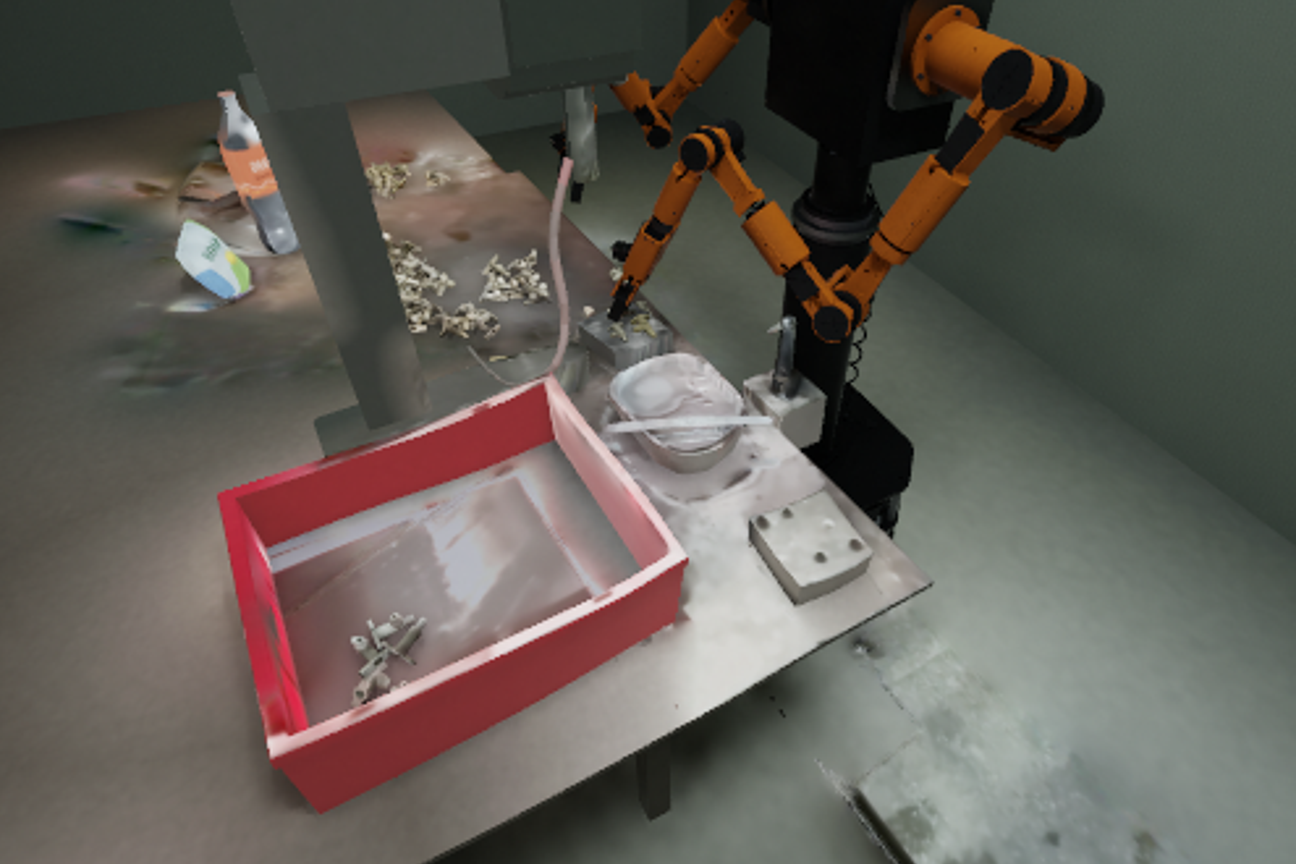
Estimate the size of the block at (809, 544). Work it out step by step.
Real span ≈ 14.4 cm
Edges: (783, 505), (839, 588)
Span in the image = √((839 − 783)² + (588 − 505)²) = 100 px
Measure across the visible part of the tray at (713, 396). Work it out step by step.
Real span ≈ 21.5 cm
Edges: (608, 387), (735, 387)
Span in the image = 735 − 608 = 127 px
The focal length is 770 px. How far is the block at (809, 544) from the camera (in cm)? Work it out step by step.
Depth = focal length × real span / span in the image = 770 × 14.4 / 100 = 110.9 cm
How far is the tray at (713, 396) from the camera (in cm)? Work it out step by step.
Depth = focal length × real span / span in the image = 770 × 21.5 / 127 = 130.4 cm
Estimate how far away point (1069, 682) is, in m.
1.870
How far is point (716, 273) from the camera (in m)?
3.157
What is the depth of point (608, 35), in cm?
97.3
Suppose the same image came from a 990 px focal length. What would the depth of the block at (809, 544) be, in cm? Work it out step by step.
Depth = focal length × real span / span in the image = 990 × 14.4 / 100 = 142.6 cm
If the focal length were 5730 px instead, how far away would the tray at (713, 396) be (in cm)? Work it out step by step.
Depth = focal length × real span / span in the image = 5730 × 21.5 / 127 = 970.0 cm
